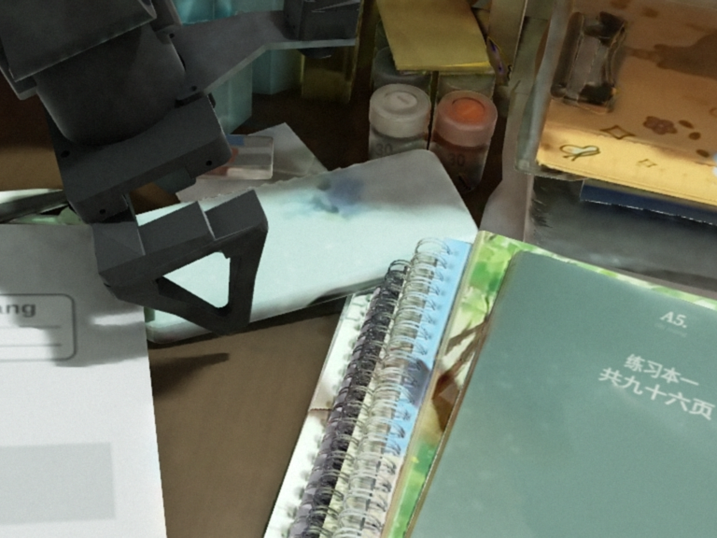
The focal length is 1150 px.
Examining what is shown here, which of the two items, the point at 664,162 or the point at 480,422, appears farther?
the point at 664,162

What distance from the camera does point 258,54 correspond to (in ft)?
1.507

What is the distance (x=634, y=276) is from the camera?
0.508 m

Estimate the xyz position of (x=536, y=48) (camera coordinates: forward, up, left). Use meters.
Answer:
(0.734, 0.141, -0.113)

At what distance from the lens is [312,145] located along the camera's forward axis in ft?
2.102

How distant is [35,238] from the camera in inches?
20.17

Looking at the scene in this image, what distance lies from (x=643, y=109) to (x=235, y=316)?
0.229 meters

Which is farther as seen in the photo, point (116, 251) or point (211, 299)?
point (211, 299)

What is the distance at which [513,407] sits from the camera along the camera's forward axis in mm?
436

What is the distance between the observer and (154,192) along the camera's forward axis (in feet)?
1.967

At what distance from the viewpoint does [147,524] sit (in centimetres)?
41.8

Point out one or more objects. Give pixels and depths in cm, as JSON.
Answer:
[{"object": "blue spiral notebook", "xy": [419, 378], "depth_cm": 45.8}]

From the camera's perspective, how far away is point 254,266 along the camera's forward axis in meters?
0.469

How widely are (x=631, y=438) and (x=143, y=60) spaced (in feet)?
0.762

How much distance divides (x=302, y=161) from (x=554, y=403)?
23.8 cm

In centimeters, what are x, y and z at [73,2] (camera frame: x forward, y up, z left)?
(39.1, 9.2, 9.8)

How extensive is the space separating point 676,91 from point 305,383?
9.64 inches

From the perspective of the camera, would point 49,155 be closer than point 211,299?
No
